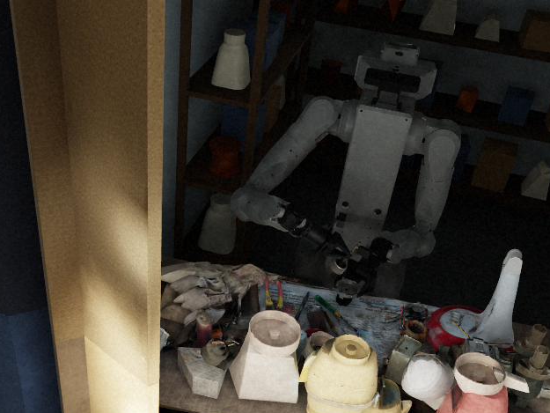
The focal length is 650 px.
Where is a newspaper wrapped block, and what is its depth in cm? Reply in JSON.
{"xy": [190, 363], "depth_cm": 171.4}
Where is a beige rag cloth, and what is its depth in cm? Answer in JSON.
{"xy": [197, 283], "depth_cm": 193.4}
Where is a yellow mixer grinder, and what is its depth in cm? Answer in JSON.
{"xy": [356, 393], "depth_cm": 157.7}
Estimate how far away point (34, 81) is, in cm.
101.9
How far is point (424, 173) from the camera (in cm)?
233.2
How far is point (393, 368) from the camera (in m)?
1.789
